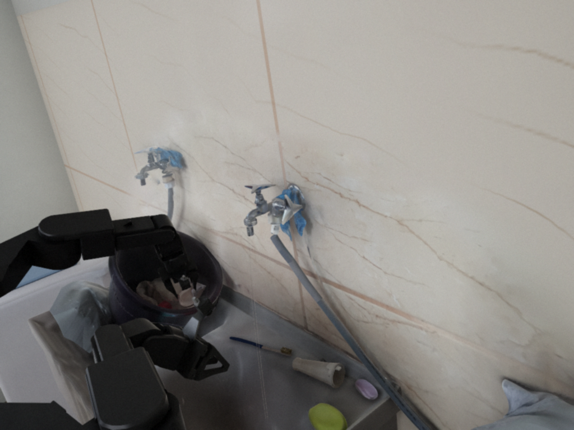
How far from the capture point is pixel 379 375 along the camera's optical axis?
1.048 meters

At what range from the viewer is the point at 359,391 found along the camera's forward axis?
109.0 cm

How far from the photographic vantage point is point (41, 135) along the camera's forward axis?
7.900ft

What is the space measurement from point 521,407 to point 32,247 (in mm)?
1074

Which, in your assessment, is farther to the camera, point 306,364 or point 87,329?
point 87,329

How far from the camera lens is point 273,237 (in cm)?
109.0

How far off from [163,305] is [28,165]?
53.16 inches

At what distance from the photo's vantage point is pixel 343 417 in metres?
1.015

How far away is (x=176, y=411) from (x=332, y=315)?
1.793 feet

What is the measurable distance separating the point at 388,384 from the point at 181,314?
22.61 inches

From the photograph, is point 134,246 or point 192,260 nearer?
point 134,246

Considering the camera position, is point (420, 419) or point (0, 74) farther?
point (0, 74)

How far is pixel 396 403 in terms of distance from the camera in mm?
1027

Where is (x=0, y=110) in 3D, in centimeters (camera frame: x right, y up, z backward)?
(-128.8, 47.2, -227.7)

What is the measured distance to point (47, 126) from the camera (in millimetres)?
2418

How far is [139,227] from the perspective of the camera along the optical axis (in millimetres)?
1308

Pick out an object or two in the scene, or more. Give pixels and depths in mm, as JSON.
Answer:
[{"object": "light grey cloth", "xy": [521, 401], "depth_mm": 778}, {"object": "hose", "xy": [348, 338], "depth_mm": 1080}, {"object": "off-white tapered tube", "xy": [323, 372], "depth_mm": 1120}, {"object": "blue cloth", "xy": [161, 151], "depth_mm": 1484}]

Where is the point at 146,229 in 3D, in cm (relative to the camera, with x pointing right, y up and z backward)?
(-36.3, -3.8, -131.0)
